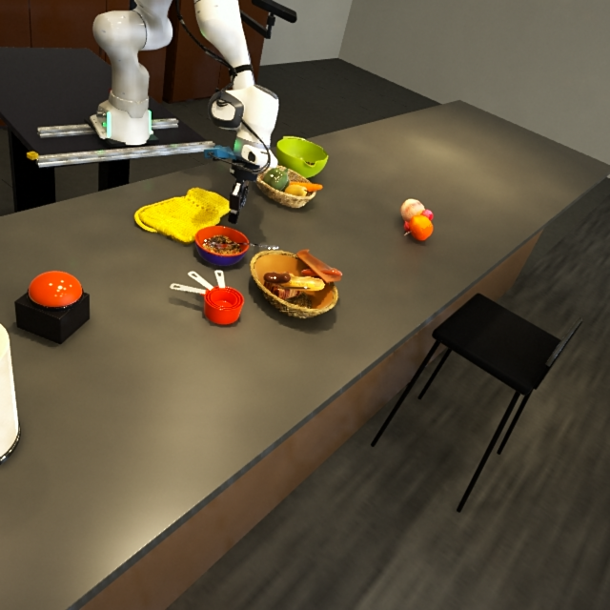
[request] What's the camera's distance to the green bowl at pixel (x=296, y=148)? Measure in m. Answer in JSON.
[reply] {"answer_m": 2.11}
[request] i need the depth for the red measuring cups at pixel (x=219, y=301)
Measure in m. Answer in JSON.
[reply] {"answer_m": 1.37}
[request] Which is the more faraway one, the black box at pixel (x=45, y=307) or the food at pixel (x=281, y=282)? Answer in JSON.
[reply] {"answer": "food"}
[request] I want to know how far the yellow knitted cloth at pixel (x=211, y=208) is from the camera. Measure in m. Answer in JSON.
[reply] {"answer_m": 1.69}
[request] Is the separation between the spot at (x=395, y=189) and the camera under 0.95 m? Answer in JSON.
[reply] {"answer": false}
